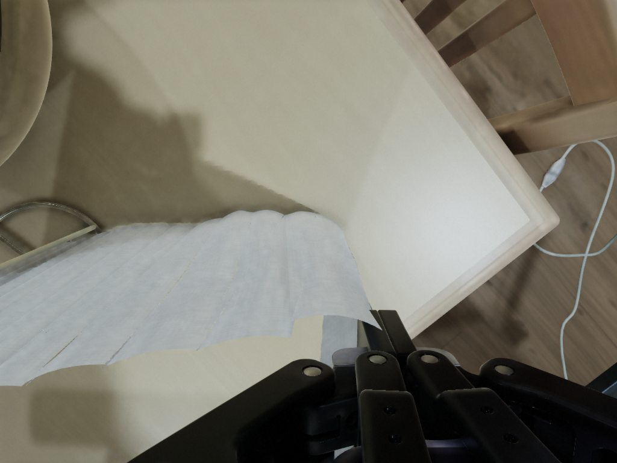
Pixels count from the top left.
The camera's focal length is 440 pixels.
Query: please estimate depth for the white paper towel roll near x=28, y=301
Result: Roughly 9in.
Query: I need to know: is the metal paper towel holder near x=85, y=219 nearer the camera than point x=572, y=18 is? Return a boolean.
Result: False
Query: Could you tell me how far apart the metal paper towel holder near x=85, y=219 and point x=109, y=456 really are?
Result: Roughly 10in.
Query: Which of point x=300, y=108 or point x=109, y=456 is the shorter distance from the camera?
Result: Point x=300, y=108.
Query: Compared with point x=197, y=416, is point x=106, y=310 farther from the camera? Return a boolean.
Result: False
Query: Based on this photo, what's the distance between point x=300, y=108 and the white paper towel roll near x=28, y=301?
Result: Roughly 10in.
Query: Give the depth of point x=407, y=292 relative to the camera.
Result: Roughly 17in.
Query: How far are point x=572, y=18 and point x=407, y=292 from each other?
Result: Roughly 10in.
